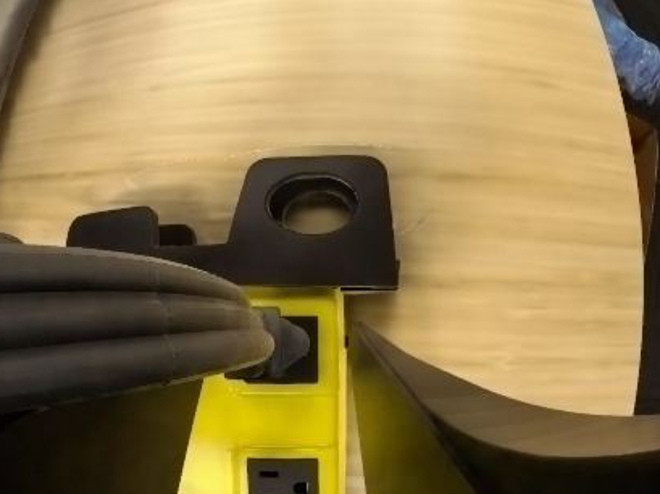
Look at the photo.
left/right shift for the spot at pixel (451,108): right 3 inches
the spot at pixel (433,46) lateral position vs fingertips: right 3 inches
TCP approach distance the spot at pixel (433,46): 6 inches
